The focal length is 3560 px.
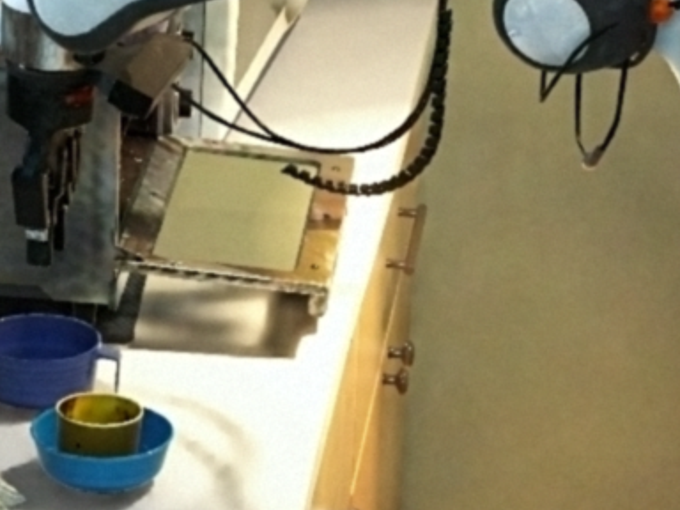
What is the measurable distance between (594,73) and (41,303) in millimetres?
1152

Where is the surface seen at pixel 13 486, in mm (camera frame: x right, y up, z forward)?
(-267, -189, 2904)

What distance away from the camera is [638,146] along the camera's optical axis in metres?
4.261

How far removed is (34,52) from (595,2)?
0.535m

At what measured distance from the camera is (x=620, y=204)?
429.0 centimetres

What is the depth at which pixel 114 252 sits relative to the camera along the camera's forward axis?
124.97 inches

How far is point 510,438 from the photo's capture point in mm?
4416

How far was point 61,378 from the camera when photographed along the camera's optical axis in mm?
3030

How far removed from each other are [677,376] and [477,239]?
0.983ft

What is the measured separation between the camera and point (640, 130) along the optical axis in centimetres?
425.3

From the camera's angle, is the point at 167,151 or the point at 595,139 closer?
the point at 167,151

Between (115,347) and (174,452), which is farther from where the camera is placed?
(115,347)

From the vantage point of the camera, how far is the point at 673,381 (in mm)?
4366

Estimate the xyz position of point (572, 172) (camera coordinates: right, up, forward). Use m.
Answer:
(0.279, 0.099, 4.281)

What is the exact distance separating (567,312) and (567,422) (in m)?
0.146

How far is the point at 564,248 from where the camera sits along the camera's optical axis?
4318mm

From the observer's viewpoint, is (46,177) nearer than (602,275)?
Yes
